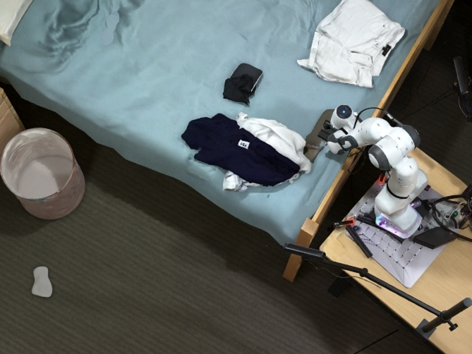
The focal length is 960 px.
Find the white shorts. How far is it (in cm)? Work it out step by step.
Location: (357, 26)
Edge pixels: (330, 81), (375, 5)
Apparent span = √((375 − 330)² + (81 − 5)²) = 88 px
Physical span ≈ 44.8 cm
Distance from the camera = focal length × physical span ÷ apparent span = 960 × 44.8 ÷ 88 = 488.7 cm
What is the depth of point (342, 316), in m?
5.177
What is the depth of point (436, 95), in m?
5.483
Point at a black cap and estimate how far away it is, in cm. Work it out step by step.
Location: (247, 80)
Edge pixels: (229, 78), (256, 89)
Apparent span = √((256 − 229)² + (89 − 78)²) = 29 px
Physical span ≈ 14.0 cm
Distance from the camera = focal length × physical span ÷ apparent span = 960 × 14.0 ÷ 29 = 463.4 cm
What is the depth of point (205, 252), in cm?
527.4
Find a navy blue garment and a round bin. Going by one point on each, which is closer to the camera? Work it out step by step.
Navy blue garment: pixel (231, 139), depth ≈ 448.4 cm
Round bin: pixel (37, 177), depth ≈ 538.9 cm
Comparison: 448.4 < 538.9
Closer: navy blue garment
